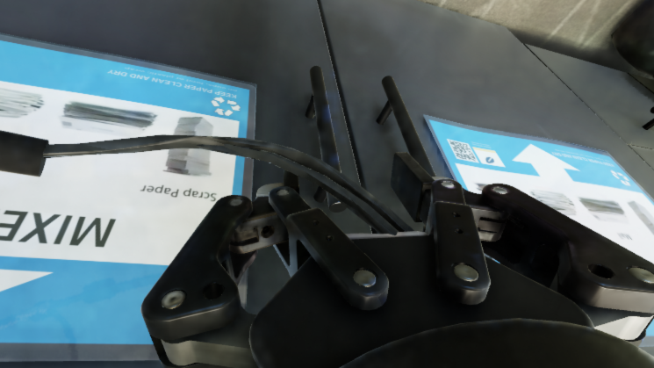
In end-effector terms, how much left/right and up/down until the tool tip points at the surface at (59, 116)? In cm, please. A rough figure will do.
Slide 19 cm to the left and 2 cm up.
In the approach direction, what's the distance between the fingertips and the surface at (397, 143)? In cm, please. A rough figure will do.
Roughly 12 cm ahead of the tips.
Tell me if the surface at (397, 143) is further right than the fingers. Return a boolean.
True
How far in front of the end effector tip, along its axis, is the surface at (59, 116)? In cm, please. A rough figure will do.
Around 6 cm to go.
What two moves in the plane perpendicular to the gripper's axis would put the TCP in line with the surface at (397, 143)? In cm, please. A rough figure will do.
To center the surface at (397, 143) on the tool axis, the gripper moves 8 cm to the right and 3 cm down.
